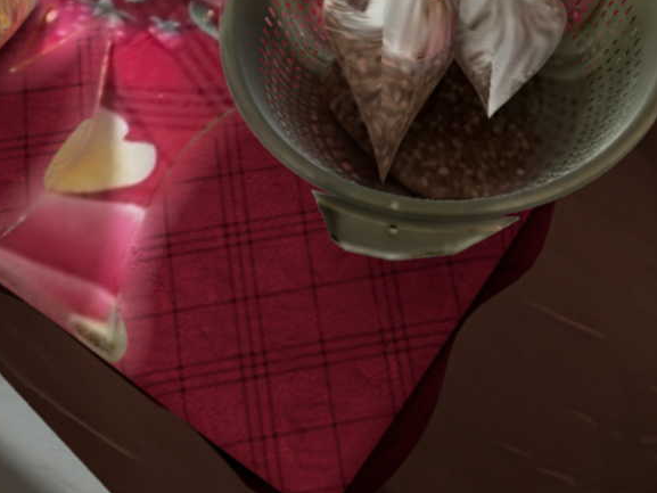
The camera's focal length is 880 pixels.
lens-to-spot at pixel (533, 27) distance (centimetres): 50.0
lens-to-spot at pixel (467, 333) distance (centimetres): 124.9
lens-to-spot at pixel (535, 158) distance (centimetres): 54.2
